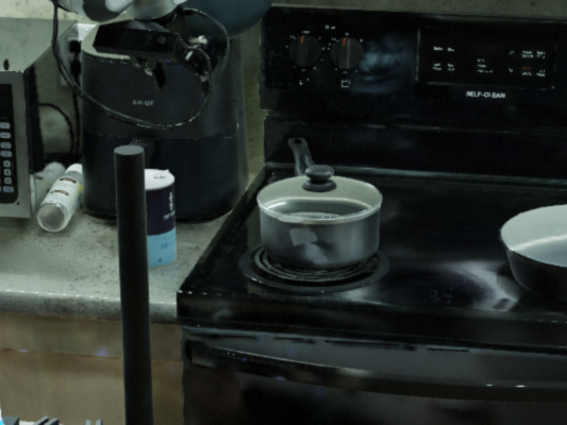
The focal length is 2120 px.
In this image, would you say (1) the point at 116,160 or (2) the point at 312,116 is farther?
(2) the point at 312,116

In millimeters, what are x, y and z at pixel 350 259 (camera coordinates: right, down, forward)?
(101, 71, 3199)

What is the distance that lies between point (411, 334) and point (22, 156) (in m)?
0.796

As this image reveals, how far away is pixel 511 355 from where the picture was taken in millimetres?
3043

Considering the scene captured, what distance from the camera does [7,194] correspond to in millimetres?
3521

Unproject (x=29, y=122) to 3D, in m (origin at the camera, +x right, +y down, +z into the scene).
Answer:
(-0.419, -0.148, 3.492)

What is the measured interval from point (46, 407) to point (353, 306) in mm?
605

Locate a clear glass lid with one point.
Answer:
(296, 191)

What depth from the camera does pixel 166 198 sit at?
3359 millimetres

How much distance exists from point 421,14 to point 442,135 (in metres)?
0.210

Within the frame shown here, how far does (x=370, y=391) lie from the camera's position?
3.043 metres

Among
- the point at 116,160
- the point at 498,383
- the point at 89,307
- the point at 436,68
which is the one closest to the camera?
the point at 116,160

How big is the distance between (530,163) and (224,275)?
0.631 metres

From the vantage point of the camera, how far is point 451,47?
3511 millimetres

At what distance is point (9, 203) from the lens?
3526 mm

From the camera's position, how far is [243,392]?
3.157 metres

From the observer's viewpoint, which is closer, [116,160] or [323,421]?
[116,160]

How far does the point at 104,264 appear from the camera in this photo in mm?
3407

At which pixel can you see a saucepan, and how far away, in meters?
[310, 244], 3.180 meters
